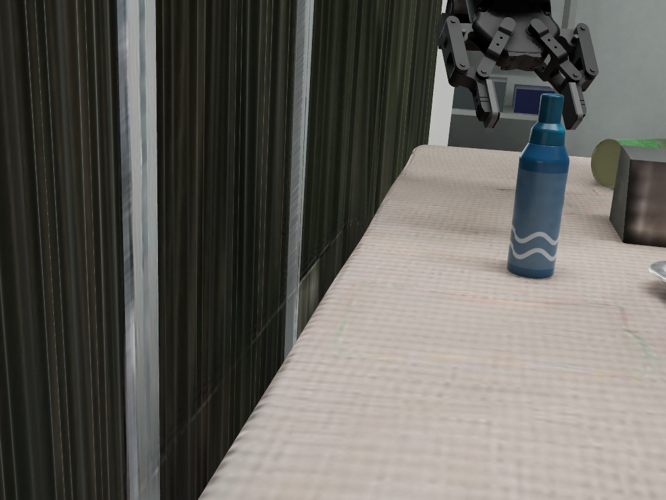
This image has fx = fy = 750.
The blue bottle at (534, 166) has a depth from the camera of 59.5 centimetres.
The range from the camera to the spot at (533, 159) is 59.4 centimetres.
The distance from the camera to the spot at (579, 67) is 68.9 centimetres.
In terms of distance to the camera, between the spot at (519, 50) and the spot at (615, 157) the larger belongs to the spot at (615, 157).
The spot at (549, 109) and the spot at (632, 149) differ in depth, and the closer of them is the spot at (549, 109).
